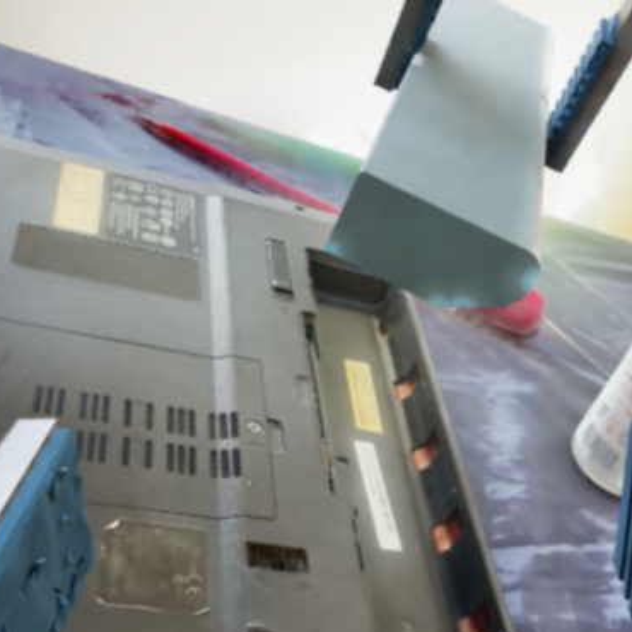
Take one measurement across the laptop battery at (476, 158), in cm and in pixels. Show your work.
Actual size ≈ 4.3 cm
Edge pixels: (385, 116), (543, 189)
Size in pixels = √((543 − 385)² + (189 − 116)²) = 174 px
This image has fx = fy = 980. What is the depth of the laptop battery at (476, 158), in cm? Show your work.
Distance = focal length × actual size ÷ size in pixels = 980 × 4.3 ÷ 174 = 24.2 cm
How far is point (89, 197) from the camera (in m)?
0.415
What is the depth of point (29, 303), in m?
0.348
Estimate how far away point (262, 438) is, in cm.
33.4
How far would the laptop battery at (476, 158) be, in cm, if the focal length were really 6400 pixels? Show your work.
Distance = focal length × actual size ÷ size in pixels = 6400 × 4.3 ÷ 174 = 158.2 cm
